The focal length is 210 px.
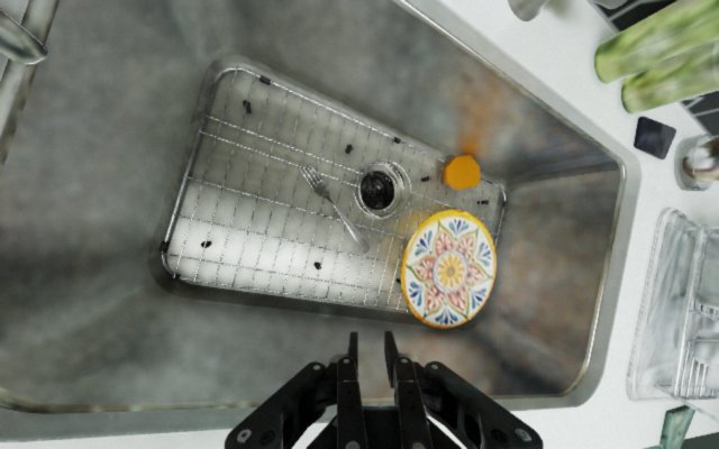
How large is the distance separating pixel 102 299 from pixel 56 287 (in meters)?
0.050

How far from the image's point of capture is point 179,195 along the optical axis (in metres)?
0.329

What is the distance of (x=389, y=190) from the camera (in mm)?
497

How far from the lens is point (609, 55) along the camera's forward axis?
11.40 inches

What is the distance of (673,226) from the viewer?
0.411 meters

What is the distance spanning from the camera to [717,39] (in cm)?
23.3

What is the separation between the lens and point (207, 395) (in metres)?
0.189

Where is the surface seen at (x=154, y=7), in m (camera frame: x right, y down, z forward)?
(-0.207, -0.220, 0.217)

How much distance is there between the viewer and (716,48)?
25.7 centimetres

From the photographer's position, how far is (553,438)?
1.029 feet

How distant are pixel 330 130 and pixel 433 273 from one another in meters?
0.378

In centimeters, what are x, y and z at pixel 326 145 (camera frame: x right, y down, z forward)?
(-6.6, -15.8, 42.9)

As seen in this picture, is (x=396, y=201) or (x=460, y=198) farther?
(x=460, y=198)

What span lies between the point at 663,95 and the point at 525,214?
0.911 ft

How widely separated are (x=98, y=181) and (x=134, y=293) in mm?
154

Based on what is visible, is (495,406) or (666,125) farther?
(666,125)

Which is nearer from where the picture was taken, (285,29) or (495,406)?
(495,406)
